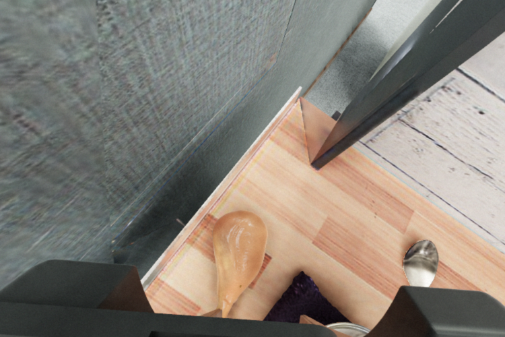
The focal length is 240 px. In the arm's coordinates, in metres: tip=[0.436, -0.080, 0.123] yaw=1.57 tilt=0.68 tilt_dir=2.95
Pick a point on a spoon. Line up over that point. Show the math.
Spoon: pixel (424, 258)
Where the gripper would land: (251, 301)
Gap right in the picture ≈ 0.163 m
Gap up in the picture ≈ 0.045 m
Picture right, in the arm's axes = (cos(yaw), sin(yaw)) = (cos(1.57), sin(1.57)) = (0.001, 1.000)
Picture up, in the arm's axes = (-sin(yaw), cos(yaw)) = (-1.000, 0.001)
Move = gap right × picture right + gap up × picture up = 0.163 × (0.001, 1.000) + 0.045 × (-1.000, 0.001) = (-0.045, 0.163) m
Target = tip + move = (0.436, -0.080) + (-0.045, 0.163) = (0.391, 0.083) m
Length of the move = √((-0.045)² + 0.163²) = 0.169 m
Lined up before moving (within 0.02 m)? 0.169 ≥ 0.02, so no
